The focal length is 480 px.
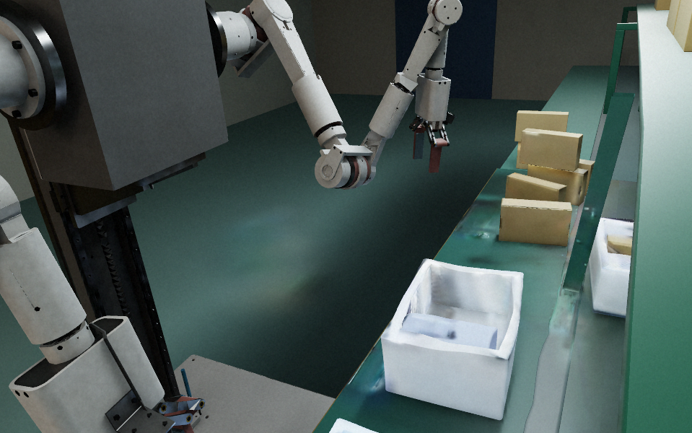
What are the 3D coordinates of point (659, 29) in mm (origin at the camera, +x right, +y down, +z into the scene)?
(1166, -696, 1776)

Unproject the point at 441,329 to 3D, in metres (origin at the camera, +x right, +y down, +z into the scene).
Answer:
(0.166, 0.195, 0.827)

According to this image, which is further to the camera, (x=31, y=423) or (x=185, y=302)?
(x=185, y=302)

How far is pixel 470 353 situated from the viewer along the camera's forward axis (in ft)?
2.455

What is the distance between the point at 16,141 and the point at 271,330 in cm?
150.8

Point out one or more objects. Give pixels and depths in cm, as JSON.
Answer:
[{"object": "green upright post", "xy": [620, 116], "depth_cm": 88.9}, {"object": "white box", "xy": [426, 375], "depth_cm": 79.3}, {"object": "brown carton", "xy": [539, 143], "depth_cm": 150.7}]

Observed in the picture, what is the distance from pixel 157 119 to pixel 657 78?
0.914 metres

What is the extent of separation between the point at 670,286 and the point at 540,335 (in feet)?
2.324

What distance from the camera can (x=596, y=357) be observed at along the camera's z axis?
0.887 meters

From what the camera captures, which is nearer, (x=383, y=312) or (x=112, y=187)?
(x=112, y=187)

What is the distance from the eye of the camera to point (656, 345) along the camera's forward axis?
0.824ft

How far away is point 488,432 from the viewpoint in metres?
0.753

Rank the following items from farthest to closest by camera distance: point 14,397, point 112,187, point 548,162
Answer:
point 14,397
point 548,162
point 112,187

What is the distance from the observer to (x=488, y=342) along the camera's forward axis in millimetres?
787

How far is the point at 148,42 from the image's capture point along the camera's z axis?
72.8 cm

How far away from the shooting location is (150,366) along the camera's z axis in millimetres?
414

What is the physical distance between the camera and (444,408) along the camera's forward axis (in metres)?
0.803

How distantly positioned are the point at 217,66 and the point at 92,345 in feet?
2.112
